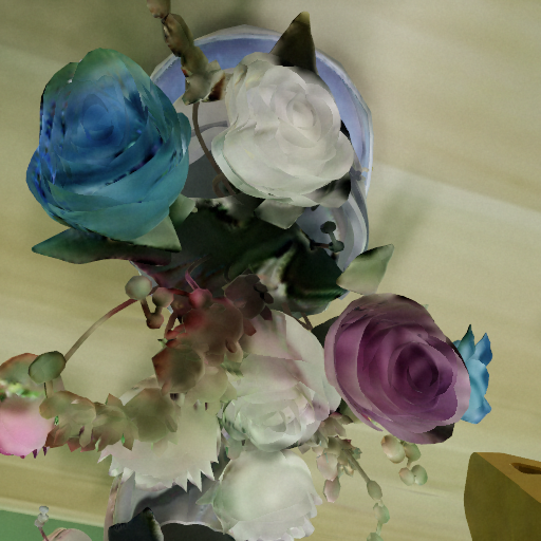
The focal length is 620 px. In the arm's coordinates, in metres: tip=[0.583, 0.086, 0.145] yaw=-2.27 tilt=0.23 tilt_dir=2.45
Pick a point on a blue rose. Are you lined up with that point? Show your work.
Blue rose: at (78, 170)
Spot straight below the gripper: (237, 333)
Offset right in the picture ≈ -0.032 m
Offset up in the picture ≈ 0.047 m
Picture right, in the arm's axes = (cos(yaw), sin(yaw)) = (cos(-2.27), sin(-2.27)) = (-0.644, -0.765)
Picture up, in the arm's axes = (-sin(yaw), cos(yaw)) = (0.765, -0.644)
Move = offset right × picture right + offset up × picture up = -0.032 × (-0.644, -0.765) + 0.047 × (0.765, -0.644) = (0.057, -0.006) m
Target = tip + move = (0.583, 0.086) + (0.057, -0.006) = (0.640, 0.080) m
Distance to move = √(0.057² + (-0.006)²) = 0.057 m
Lined up (within 0.02 m)? 0.057 ≥ 0.02, so no
